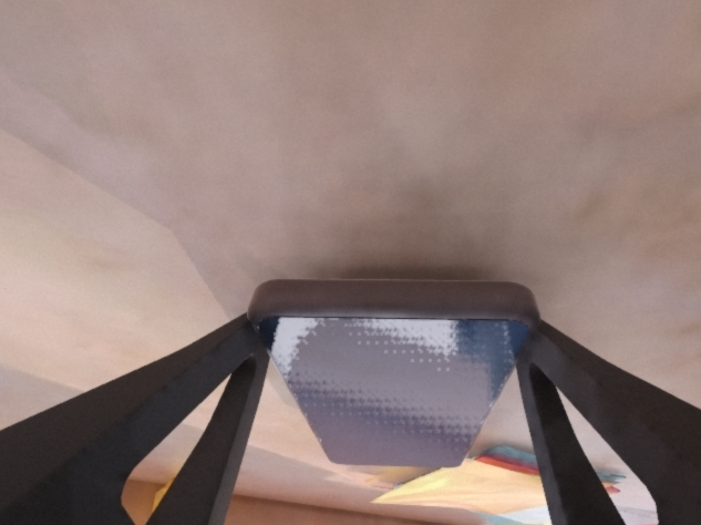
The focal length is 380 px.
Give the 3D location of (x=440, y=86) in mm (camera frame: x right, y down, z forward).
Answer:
(19, -35, 71)

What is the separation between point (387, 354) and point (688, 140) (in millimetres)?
90

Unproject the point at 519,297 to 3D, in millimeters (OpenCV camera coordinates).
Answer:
(44, 8, 90)

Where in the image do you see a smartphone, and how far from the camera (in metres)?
(397, 385), 0.128 metres

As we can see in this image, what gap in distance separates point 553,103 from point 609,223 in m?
0.042

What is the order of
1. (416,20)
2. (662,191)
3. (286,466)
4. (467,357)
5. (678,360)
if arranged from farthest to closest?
1. (286,466)
2. (678,360)
3. (467,357)
4. (662,191)
5. (416,20)

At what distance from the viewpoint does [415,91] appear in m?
0.072

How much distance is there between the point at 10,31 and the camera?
0.074m

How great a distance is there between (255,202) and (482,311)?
0.064 meters

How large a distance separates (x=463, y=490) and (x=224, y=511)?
262 millimetres

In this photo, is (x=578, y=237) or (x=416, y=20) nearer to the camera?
(x=416, y=20)

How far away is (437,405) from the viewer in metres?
0.140

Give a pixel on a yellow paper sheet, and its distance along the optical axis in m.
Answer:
(490, 480), 0.268 m

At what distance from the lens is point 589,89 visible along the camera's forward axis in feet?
0.220

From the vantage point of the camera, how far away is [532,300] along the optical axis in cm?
9.1

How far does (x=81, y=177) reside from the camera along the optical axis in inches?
3.93

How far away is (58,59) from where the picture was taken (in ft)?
0.251

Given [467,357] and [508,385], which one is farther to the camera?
[508,385]

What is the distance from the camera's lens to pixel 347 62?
0.228 ft
